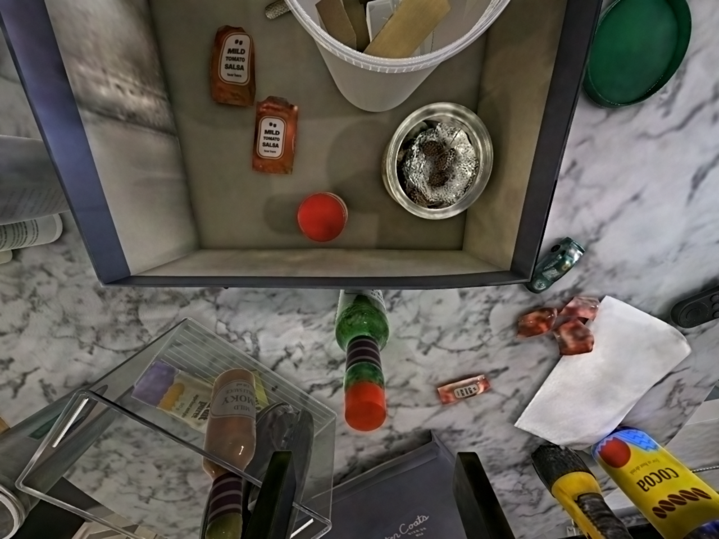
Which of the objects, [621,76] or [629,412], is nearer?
[621,76]

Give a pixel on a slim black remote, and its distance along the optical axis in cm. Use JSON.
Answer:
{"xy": [694, 306], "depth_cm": 30.0}

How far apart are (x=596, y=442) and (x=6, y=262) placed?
2.705ft

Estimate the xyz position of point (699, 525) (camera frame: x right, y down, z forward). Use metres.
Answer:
(0.373, 0.282, 0.271)

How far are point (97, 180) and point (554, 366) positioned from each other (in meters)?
0.522

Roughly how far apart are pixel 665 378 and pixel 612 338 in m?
0.126

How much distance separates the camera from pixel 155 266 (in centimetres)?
21.9

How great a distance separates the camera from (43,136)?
0.473 ft

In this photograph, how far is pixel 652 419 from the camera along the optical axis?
374 millimetres

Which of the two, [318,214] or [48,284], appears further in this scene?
[48,284]

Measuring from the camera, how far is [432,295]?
307mm

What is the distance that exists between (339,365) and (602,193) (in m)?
0.372

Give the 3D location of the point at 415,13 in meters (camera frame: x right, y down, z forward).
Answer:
(0.038, -0.171, 0.165)

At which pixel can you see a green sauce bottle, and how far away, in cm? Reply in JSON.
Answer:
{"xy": [372, 327], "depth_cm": 19.8}

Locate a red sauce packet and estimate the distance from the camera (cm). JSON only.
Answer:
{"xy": [284, 114], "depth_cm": 24.0}

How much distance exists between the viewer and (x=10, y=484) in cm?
23.5

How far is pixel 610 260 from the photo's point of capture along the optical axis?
0.296 metres

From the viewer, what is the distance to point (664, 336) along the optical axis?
0.318 metres

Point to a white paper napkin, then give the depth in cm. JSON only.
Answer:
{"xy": [627, 346], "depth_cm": 32.7}

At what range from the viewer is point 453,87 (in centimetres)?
23.7

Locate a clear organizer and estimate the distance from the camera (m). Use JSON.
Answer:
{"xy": [213, 389], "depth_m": 0.258}

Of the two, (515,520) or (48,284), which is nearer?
(48,284)
